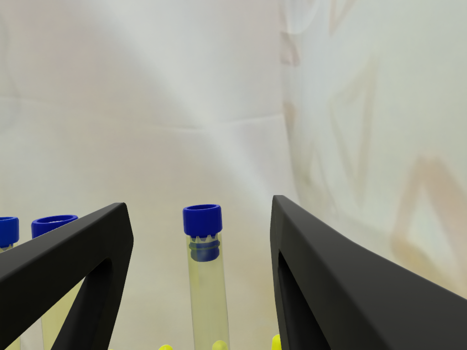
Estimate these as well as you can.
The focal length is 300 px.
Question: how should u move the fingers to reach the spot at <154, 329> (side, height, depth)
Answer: Move 0.078 metres to the left, 0.264 metres down and 0.137 metres forward.

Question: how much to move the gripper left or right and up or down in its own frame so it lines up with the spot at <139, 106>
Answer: To center the spot at <139, 106> on the tool axis, the gripper moves 0.093 metres to the left and 0.049 metres down.

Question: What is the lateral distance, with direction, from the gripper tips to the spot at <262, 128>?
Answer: For the spot at <262, 128>: 0.045 metres to the right.

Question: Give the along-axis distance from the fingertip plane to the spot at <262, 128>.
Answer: Around 0.282 metres to go.

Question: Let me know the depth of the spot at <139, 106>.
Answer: The spot at <139, 106> sits about 0.327 metres away.

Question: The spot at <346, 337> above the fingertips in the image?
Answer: No.

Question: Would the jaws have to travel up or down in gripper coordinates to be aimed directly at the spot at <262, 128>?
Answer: For pointing at the spot at <262, 128>, the required vertical shift in the end effector's frame is down.

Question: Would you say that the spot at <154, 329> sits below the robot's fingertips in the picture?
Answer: Yes.

